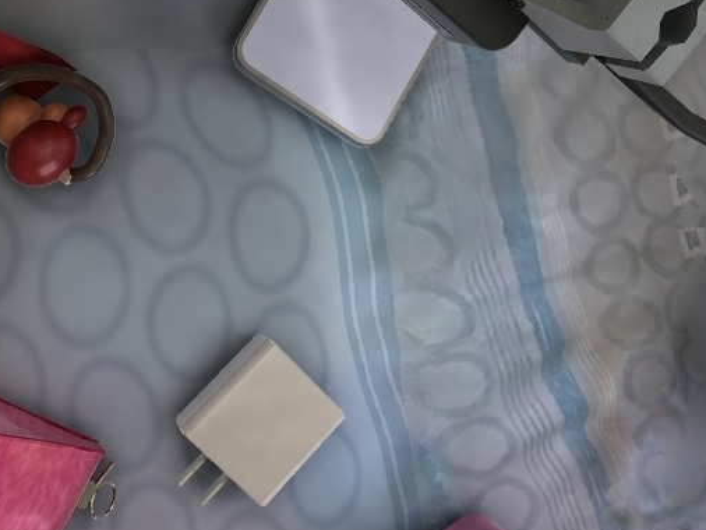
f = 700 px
Q: Could you estimate how far pixel 518,424 is from the camera, in cm?
A: 33.8
Q: Would the white charger plug located at 293,417 be more than 12 cm from the camera in this shot? (Y/N)
A: Y
Q: Is distance camera to pixel 95,253 smaller than 50 cm? (Y/N)
A: Y
Q: Find the depth of pixel 515,424. I need it in cm.
A: 33.8
Q: From where this photo was taken, how far away is pixel 586,134, in cm?
A: 34.6
Q: the depth at pixel 209,377, in cm?
A: 29.9
Q: Estimate the real-world distance between pixel 518,424 and the white charger plug located at 293,417. I need it in cm.
A: 11.7
Q: I want to know how far pixel 519,315 is from the camera. I need it in cm.
A: 34.0
